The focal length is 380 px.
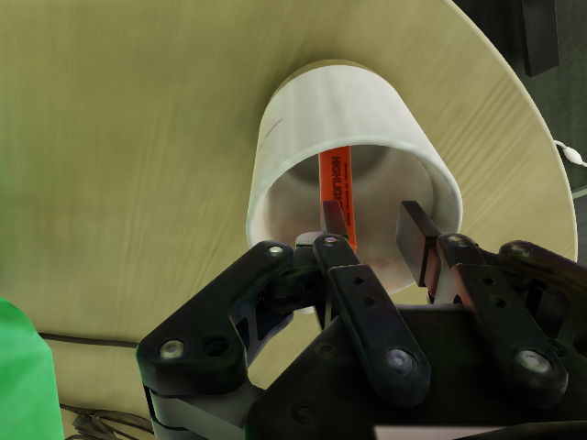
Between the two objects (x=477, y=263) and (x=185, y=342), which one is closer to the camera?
(x=185, y=342)

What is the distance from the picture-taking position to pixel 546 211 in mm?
294

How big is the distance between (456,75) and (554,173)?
0.373ft

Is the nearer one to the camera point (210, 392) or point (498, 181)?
point (210, 392)

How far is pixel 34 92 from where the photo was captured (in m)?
0.231

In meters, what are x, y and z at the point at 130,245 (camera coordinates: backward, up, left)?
(-0.310, -0.021, 0.133)

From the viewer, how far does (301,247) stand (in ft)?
0.434

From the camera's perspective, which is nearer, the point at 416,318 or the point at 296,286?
the point at 416,318

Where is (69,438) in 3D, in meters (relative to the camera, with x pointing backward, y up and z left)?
(-0.458, -0.265, 0.271)

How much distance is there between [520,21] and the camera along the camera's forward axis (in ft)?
2.752

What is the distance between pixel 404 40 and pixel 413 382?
20.3 centimetres

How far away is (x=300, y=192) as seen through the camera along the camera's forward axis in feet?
0.765

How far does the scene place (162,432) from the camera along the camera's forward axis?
0.284ft

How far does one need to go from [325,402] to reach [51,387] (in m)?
0.249

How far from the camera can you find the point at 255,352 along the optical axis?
11.2 cm

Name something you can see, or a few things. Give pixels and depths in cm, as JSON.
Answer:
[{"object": "black cables", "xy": [83, 424], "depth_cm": 48.7}]

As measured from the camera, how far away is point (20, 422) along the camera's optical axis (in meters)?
0.216

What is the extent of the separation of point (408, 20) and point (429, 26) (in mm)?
13
